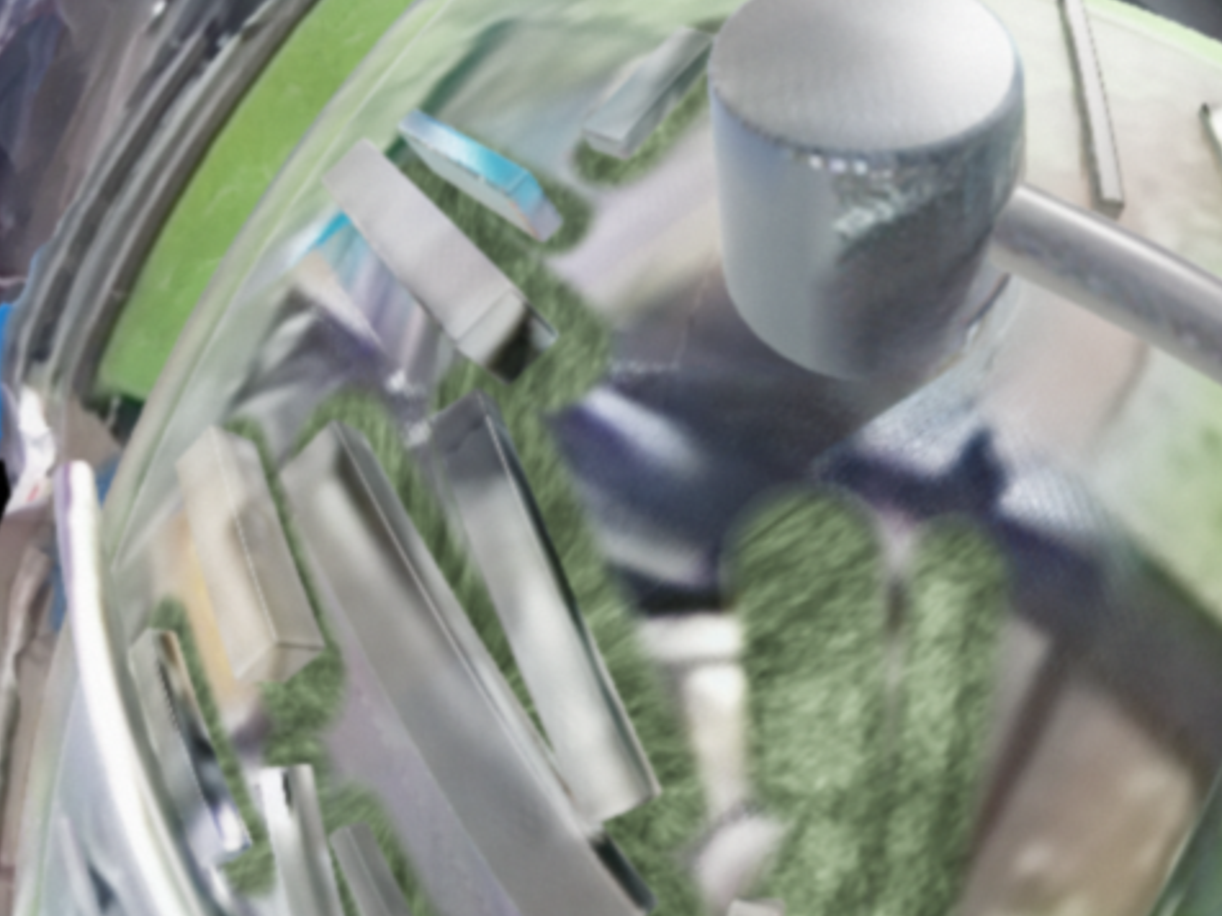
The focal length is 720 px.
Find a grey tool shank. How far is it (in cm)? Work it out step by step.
Location: (567, 657)
Endpoints: (499, 622), (573, 590)
Apparent size = √((573 − 499)² + (622 − 590)²) = 81 px
Physical size ≈ 1.4 cm
Depth = focal length × physical size / apparent size = 720 × 1.4 / 81 = 12.4 cm
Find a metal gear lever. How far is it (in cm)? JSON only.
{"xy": [935, 253], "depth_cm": 9.1}
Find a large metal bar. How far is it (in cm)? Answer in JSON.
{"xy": [492, 775], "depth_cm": 11.3}
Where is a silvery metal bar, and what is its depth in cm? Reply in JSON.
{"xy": [310, 858], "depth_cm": 12.3}
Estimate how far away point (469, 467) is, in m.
0.128
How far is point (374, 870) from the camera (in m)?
0.121
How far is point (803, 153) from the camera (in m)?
0.078
